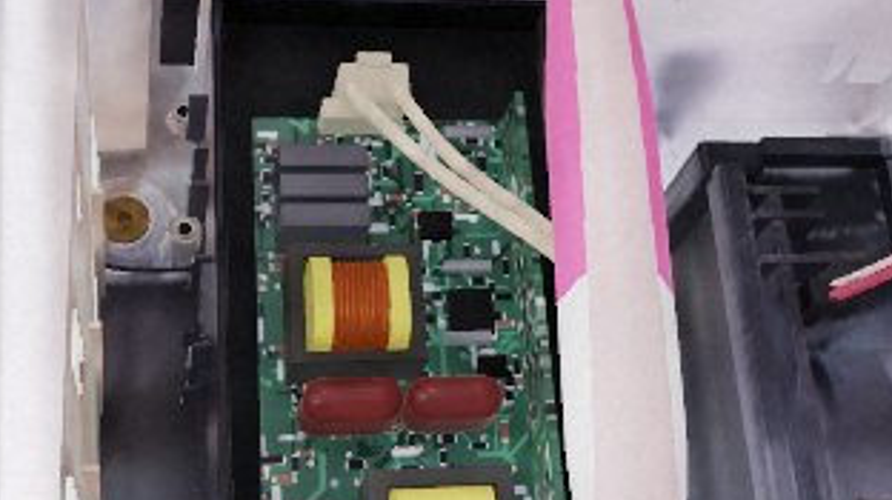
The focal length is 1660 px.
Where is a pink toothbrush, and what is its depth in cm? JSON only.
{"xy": [630, 435], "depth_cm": 14.5}
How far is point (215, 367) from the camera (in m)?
0.267
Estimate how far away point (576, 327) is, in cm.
15.0
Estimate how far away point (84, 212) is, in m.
0.244
